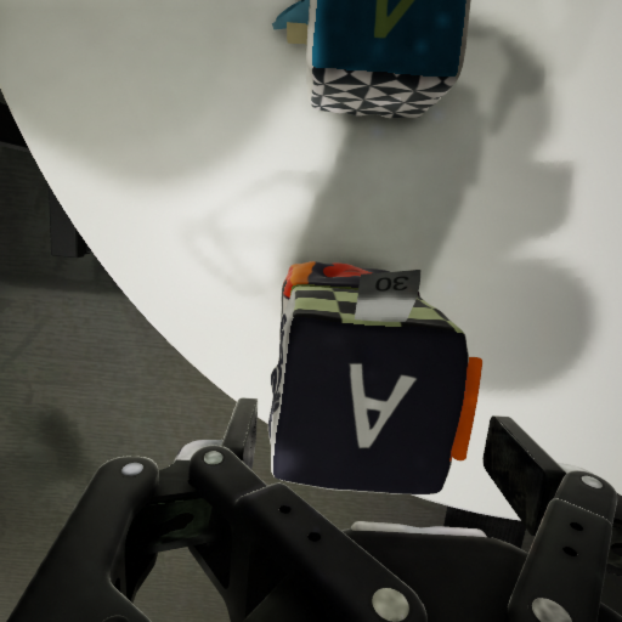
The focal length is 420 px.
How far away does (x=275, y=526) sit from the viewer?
0.080 m

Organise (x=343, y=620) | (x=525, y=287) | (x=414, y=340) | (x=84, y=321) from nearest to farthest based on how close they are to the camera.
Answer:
(x=343, y=620), (x=414, y=340), (x=525, y=287), (x=84, y=321)

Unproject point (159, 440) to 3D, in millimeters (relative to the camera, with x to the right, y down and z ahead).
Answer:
(-417, 357, 1157)

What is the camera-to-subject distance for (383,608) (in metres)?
0.065

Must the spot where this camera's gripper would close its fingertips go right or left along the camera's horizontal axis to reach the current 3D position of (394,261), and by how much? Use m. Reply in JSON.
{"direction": "right", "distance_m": 0.040}

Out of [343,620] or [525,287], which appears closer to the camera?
[343,620]

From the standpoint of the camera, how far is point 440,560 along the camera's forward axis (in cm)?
8.3

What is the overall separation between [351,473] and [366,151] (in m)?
0.219

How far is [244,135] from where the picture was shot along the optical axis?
295mm

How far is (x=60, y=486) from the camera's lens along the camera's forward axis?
3.902 ft

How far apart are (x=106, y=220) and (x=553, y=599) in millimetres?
325

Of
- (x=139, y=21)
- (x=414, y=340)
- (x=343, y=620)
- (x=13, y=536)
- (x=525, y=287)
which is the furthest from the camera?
(x=13, y=536)

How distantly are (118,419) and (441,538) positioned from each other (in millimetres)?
1216

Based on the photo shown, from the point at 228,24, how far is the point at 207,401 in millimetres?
983

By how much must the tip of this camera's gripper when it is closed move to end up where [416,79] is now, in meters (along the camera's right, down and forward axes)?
(0.031, -0.159, 0.047)

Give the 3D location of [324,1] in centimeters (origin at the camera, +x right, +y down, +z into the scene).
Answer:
(0.7, -15.1, 20.6)

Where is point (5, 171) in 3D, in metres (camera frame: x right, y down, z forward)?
(-0.727, -0.331, 1.000)

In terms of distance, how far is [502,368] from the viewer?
0.336m

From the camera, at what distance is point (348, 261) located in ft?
1.035

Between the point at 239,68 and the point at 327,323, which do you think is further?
the point at 239,68

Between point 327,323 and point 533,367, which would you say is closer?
point 327,323

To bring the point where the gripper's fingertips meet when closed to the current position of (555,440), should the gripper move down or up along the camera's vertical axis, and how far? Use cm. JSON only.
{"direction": "down", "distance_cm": 6.7}

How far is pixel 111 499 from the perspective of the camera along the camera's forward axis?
0.294ft

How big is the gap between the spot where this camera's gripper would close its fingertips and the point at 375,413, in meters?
0.006

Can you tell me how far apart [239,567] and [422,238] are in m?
0.267

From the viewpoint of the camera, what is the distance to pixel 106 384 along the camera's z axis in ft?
3.677
